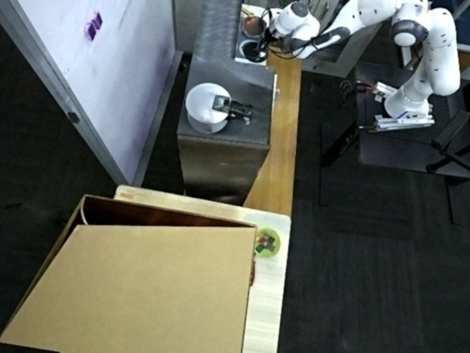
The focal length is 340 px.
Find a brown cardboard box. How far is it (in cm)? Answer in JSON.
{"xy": [187, 271], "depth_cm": 106.4}
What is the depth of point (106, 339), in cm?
96.0
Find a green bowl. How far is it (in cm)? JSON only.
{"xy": [274, 234], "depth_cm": 144.9}
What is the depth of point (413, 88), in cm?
147.3
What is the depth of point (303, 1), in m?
2.11
